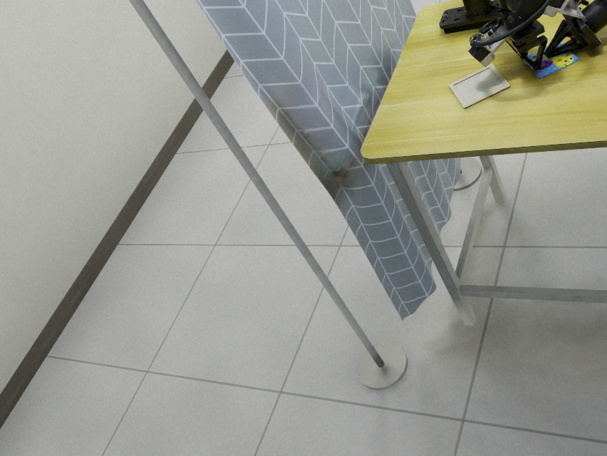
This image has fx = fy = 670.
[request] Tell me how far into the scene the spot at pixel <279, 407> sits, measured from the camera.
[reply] 6.9 feet
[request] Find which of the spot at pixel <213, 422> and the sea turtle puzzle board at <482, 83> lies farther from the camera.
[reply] the spot at pixel <213, 422>
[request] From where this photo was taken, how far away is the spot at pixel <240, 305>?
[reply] 8.2 feet
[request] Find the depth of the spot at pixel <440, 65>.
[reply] 5.4 feet
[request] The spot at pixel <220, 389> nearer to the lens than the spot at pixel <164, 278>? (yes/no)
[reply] yes
